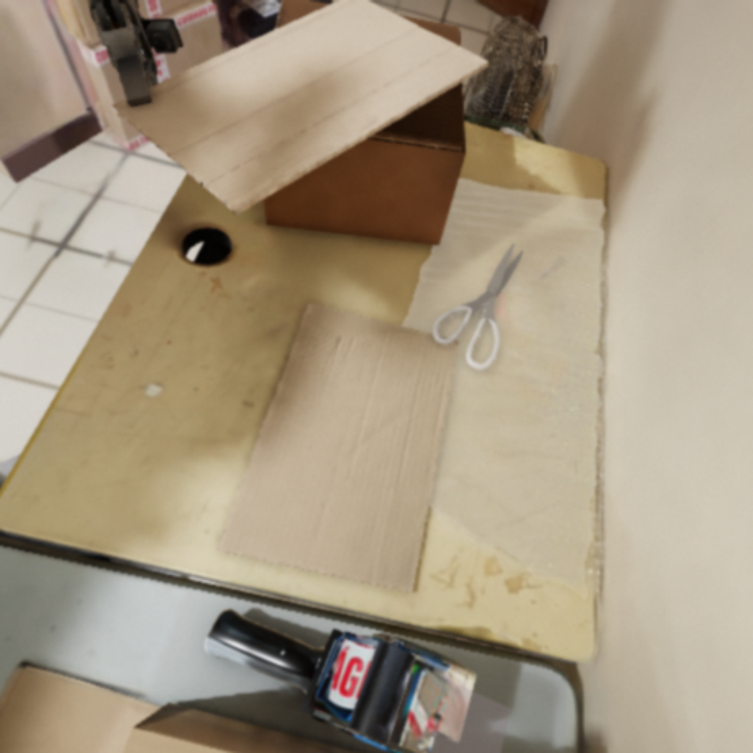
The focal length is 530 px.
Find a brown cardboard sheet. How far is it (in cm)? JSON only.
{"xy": [312, 110], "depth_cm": 48.2}
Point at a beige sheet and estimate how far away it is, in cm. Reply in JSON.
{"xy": [525, 469], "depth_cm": 59.2}
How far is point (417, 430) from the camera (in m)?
0.588
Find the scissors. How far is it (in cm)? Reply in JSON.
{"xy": [492, 293], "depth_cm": 69.0}
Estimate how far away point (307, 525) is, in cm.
52.2
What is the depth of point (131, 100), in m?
0.486
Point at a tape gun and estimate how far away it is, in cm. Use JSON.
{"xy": [448, 716], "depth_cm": 38.1}
